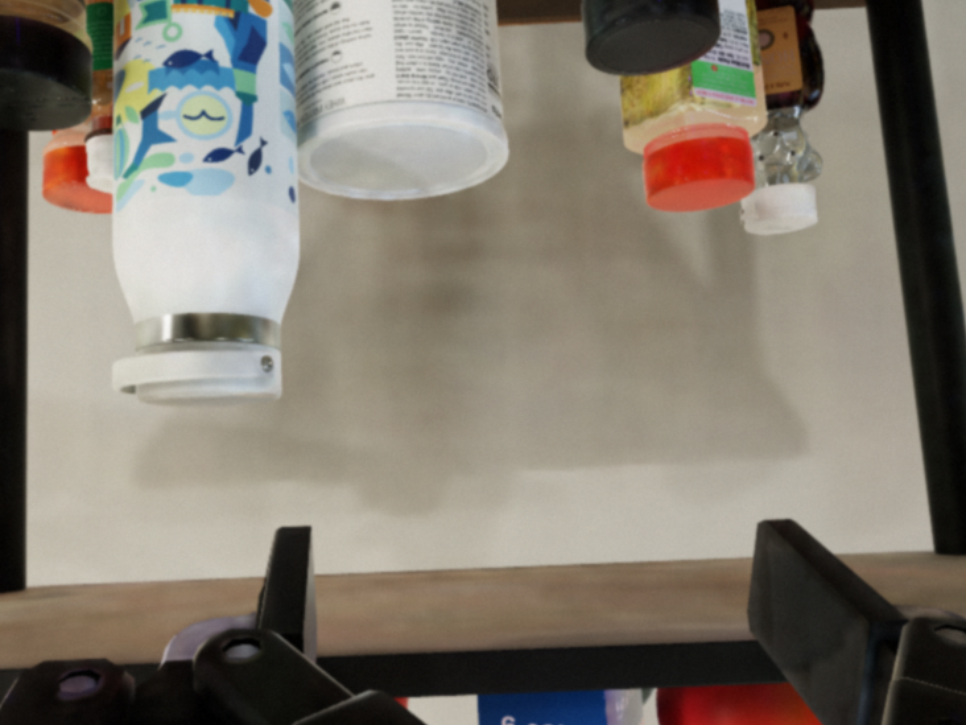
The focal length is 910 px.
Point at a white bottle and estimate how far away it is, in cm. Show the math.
Pixel: (202, 151)
Edges: (112, 171), (297, 171)
Size in pixels = 297 - 112 = 185 px
Real size ≈ 7.5 cm
Depth = focal length · real size / size in pixels = 910 · 7.5 / 185 = 36.9 cm
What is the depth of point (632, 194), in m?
0.676
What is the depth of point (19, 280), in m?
0.525
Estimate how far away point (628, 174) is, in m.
0.677
